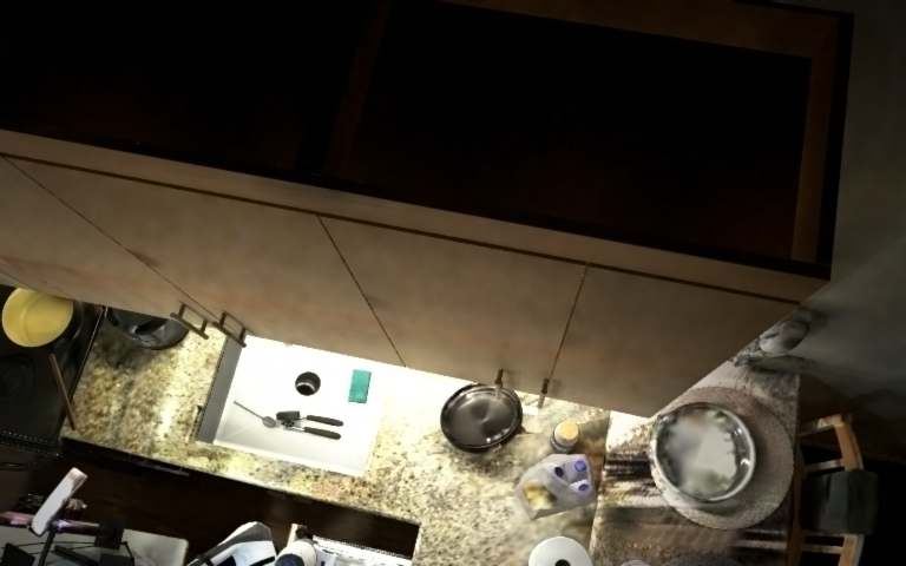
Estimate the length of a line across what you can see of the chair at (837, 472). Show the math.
True span ≈ 37.2 cm
Endpoints: (831, 554), (843, 412)
Span in the image = √((843 - 831)² + (554 - 412)²) = 143 px
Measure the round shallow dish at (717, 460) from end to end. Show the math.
True span ≈ 26.6 cm
Endpoints: (667, 415), (741, 489)
Span in the image = √((741 - 667)² + (489 - 415)²) = 105 px
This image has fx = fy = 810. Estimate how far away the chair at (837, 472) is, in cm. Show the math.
Depth = focal length · true span / span in the image = 810 · 37.2 / 143 = 210.7 cm
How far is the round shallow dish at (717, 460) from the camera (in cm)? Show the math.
Depth = focal length · true span / span in the image = 810 · 26.6 / 105 = 205.2 cm
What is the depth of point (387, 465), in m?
2.345
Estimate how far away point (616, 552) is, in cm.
212.7
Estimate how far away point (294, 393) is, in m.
2.579
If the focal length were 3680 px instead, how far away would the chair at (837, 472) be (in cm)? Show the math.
Depth = focal length · true span / span in the image = 3680 · 37.2 / 143 = 957.3 cm
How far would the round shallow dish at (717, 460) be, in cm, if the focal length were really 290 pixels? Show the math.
Depth = focal length · true span / span in the image = 290 · 26.6 / 105 = 73.5 cm
